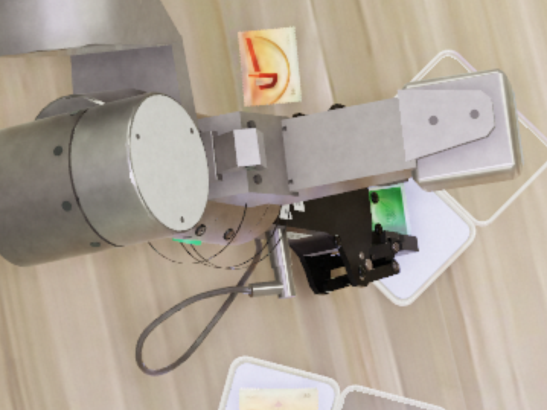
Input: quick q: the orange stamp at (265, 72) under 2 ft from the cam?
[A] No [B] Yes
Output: [A] No
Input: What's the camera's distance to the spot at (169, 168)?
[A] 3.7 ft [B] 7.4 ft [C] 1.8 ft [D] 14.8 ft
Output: [A] 3.7 ft
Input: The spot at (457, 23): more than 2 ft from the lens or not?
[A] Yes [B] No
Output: [A] Yes
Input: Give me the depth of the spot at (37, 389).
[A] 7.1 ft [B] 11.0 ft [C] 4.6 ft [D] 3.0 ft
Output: [C] 4.6 ft
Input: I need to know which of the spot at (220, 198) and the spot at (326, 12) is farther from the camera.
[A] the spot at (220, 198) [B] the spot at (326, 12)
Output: [B] the spot at (326, 12)
